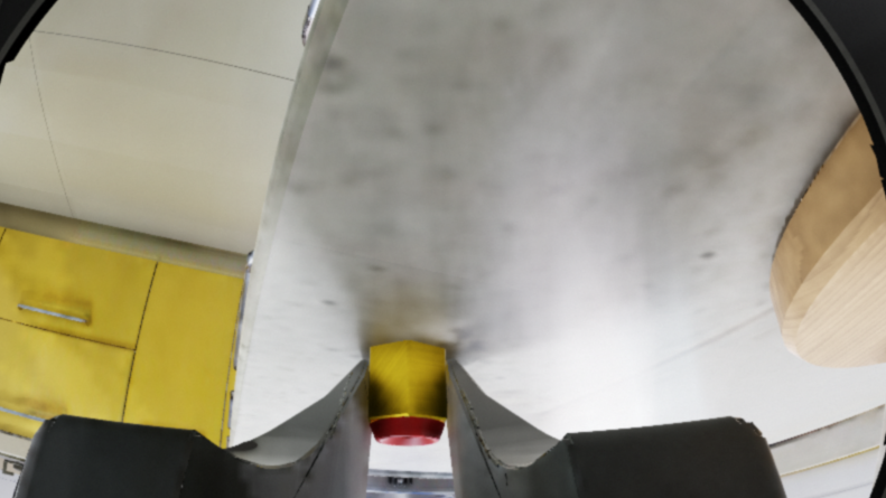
1. The hexagonal bush — how wide is it in reality? [centimeters]
2
